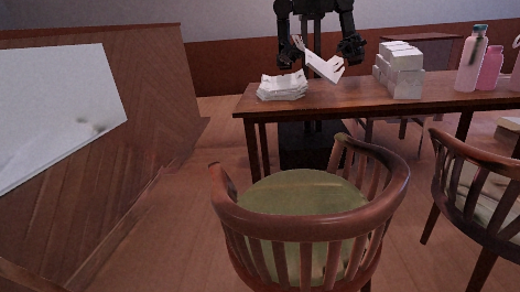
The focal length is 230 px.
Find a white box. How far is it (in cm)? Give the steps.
Position in the image: (403, 80)
Edge pixels: (386, 74), (423, 79)
Apparent span = √((423 − 386)² + (79 − 74)²) = 37 px
True span ≈ 17.9 cm
Depth = focal length × true span / apparent span = 230 × 17.9 / 37 = 111.3 cm
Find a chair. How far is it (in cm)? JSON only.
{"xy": [487, 196], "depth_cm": 84.8}
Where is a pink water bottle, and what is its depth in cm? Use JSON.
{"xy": [473, 60], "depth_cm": 112.1}
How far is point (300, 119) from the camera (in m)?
1.215
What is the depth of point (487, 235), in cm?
75.9
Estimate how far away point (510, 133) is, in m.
2.025
